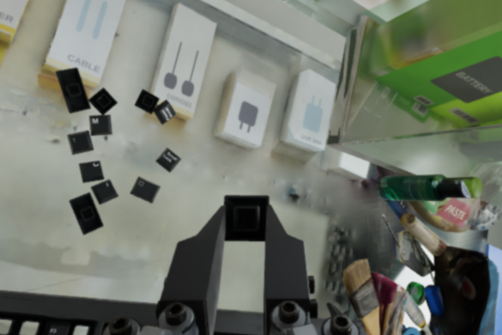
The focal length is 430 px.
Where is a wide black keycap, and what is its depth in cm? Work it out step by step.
Pixel: (71, 96)
Edge pixels: (66, 69), (80, 110)
Size in the image = sqrt((80 - 66)**2 + (110 - 69)**2) = 43 px
Actual size ~ 3.6 cm
Distance from the camera = focal length * actual size / size in the image = 430 * 3.6 / 43 = 36.0 cm
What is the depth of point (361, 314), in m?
0.516
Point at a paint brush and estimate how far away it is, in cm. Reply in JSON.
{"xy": [364, 307], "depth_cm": 52.1}
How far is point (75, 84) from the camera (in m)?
0.365
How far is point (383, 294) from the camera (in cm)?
54.9
